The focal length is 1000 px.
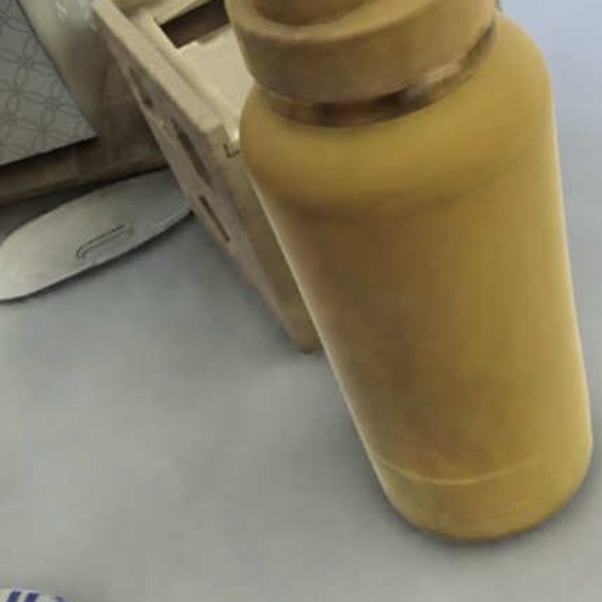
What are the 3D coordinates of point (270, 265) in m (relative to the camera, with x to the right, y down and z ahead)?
(-0.013, -0.015, 0.446)

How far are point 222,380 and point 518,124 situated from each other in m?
0.264

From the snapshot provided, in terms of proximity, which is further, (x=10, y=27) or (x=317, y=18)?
(x=10, y=27)

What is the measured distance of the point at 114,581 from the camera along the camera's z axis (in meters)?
0.436

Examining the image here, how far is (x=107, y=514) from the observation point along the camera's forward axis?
0.462 meters

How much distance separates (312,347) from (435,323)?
19.4 centimetres

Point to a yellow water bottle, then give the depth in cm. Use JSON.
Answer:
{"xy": [423, 347], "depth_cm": 30.7}

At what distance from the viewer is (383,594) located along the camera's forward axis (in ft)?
1.296

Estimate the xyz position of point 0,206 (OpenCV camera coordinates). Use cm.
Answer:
(-19.1, -6.0, 64.8)

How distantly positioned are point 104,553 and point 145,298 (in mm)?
156

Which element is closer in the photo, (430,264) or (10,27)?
(430,264)

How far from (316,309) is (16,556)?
0.742ft

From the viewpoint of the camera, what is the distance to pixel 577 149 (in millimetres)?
533

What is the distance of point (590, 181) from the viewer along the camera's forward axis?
0.514 meters

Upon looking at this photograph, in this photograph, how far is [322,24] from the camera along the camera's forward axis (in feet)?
0.791

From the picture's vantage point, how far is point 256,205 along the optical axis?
16.67 inches

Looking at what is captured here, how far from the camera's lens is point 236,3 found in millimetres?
259
